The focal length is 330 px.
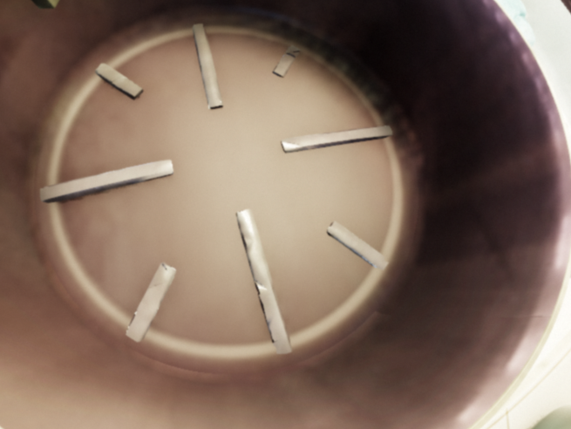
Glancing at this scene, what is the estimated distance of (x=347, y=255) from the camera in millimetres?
137

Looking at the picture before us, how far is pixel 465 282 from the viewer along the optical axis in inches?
3.70

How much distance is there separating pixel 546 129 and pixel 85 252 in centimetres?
16.9

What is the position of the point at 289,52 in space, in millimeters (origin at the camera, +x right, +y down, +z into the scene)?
(3, -84, 159)

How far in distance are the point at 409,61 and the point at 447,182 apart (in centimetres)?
5.9

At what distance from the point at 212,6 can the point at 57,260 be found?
0.458ft

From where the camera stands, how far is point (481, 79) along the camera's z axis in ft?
0.353

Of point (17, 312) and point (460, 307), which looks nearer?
point (17, 312)

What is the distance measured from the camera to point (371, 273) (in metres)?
0.137

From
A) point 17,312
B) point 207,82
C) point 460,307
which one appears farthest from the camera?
point 207,82

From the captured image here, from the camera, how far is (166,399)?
7.3 cm

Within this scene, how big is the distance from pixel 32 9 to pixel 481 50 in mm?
167

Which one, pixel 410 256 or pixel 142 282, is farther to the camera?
pixel 410 256

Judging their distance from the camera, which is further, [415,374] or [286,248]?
[286,248]

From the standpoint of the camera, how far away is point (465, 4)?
99 millimetres

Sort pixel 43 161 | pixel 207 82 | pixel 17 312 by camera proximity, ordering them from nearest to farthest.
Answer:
pixel 17 312
pixel 43 161
pixel 207 82

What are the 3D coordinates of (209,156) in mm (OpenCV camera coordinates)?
(-31, -24, 134)

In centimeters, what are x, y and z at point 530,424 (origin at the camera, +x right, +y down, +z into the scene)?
(17.6, 14.8, 15.8)

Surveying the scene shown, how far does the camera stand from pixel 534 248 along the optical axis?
0.075 metres

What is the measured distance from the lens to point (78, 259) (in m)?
0.109

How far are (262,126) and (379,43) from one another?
7.2 centimetres

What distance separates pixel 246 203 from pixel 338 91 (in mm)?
77

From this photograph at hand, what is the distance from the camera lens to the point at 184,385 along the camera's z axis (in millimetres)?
89
